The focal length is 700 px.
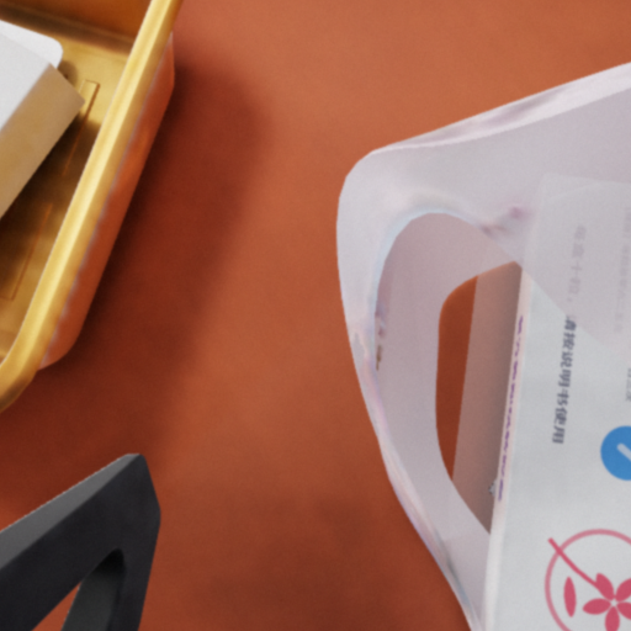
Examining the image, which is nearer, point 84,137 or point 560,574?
point 560,574

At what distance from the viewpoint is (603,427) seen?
6.19 inches

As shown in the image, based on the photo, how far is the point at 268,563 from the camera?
0.622 feet

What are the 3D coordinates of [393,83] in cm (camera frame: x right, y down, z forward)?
(2.4, -6.9, 21.0)

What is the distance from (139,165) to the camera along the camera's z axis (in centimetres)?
20.7

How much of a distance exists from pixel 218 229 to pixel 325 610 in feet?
0.358

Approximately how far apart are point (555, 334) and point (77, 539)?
11.3cm

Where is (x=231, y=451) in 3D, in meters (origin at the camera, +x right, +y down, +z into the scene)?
(-0.022, 0.037, 0.196)

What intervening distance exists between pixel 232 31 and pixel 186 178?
1.88 inches

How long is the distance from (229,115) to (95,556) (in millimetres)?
147

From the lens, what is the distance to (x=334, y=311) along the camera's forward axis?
0.200 meters

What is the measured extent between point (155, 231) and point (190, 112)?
0.121ft

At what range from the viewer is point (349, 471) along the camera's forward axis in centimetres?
19.1

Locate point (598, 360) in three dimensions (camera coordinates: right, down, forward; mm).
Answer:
(68, 11, 160)

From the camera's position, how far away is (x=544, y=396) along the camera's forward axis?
160mm

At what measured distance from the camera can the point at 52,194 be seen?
21.5cm

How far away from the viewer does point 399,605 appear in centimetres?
18.3

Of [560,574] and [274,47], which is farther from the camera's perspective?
[274,47]

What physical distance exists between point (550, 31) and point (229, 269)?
119mm

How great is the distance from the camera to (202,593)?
0.626 ft
